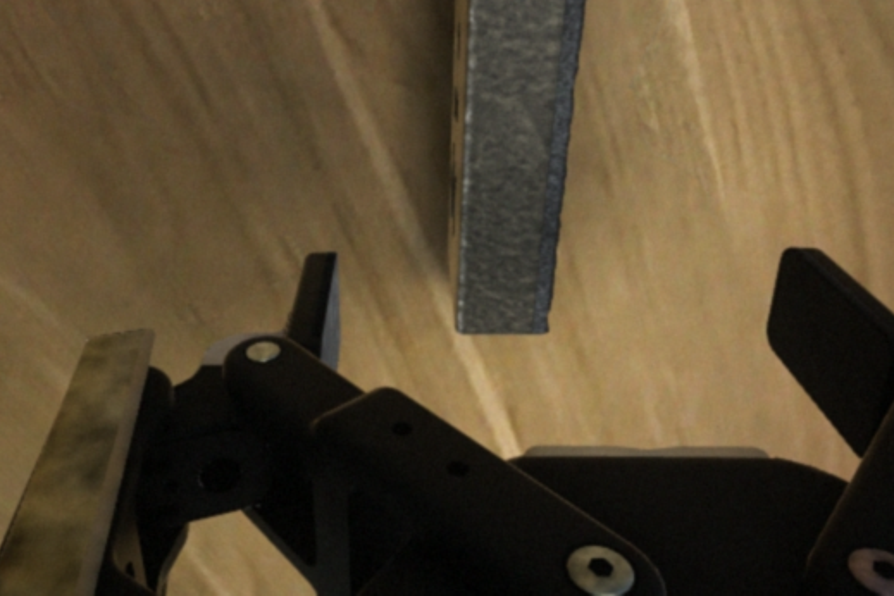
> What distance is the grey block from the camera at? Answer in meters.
0.211 metres.
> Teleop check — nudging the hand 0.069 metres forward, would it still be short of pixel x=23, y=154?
Yes.
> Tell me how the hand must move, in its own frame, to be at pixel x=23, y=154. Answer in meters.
Left 0.165 metres, down 0.014 metres, forward 0.113 metres.
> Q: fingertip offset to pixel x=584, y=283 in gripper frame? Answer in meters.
Right 0.041 metres, down 0.066 metres, forward 0.120 metres.
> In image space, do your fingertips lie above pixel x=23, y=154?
No.
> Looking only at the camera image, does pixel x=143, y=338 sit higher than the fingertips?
No.
